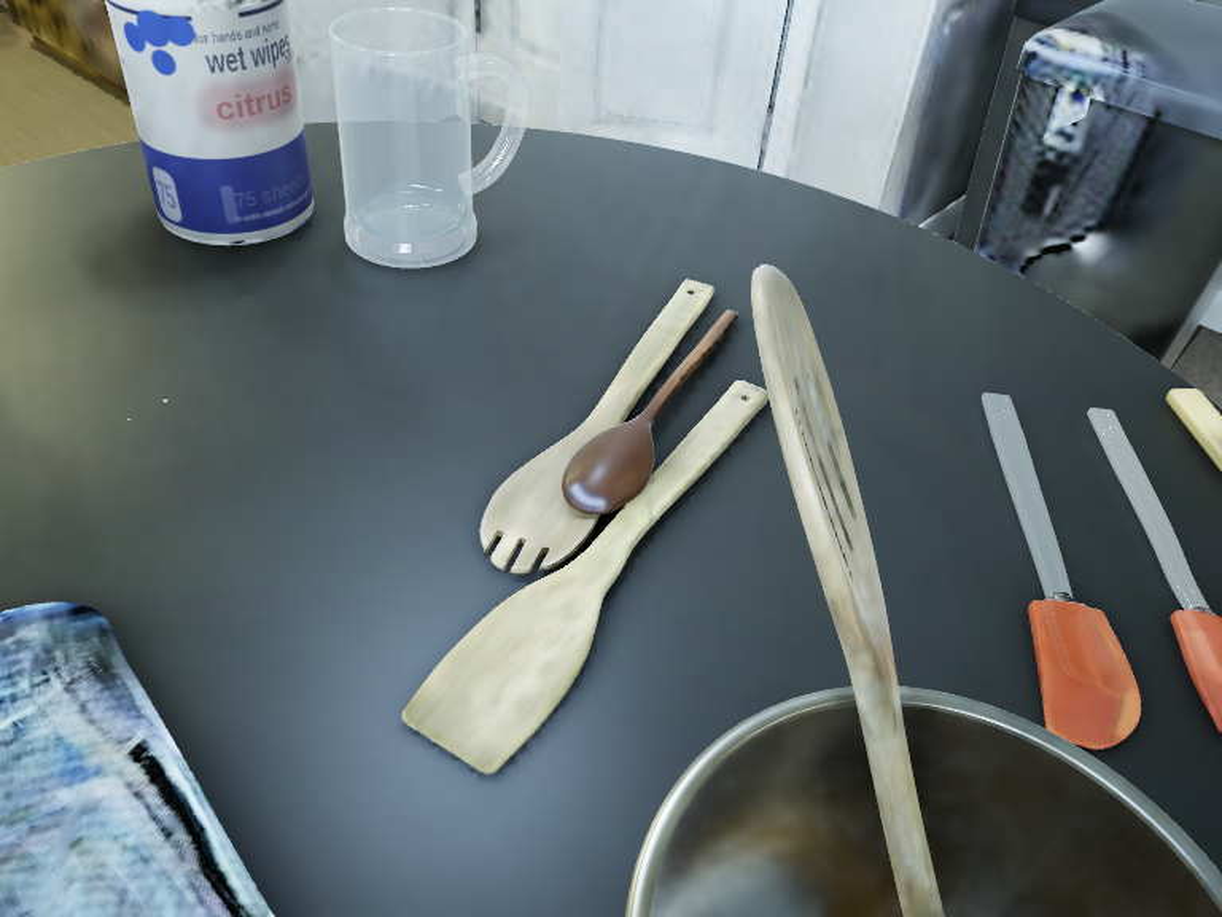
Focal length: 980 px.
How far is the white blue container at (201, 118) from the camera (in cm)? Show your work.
Physical span ≈ 10.7 cm
Edge pixels: (136, 127), (302, 106)
Apparent span = √((302 − 136)² + (127 − 106)²) = 167 px
Depth = focal length × physical span / apparent span = 980 × 10.7 / 167 = 62.8 cm
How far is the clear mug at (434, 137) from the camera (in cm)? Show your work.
Physical span ≈ 16.7 cm
Edge pixels: (424, 9), (444, 262)
Apparent span = √((444 − 424)² + (262 − 9)²) = 254 px
Depth = focal length × physical span / apparent span = 980 × 16.7 / 254 = 64.4 cm
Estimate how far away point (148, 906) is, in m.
0.333
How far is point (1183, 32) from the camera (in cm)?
148.4
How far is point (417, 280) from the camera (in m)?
0.680
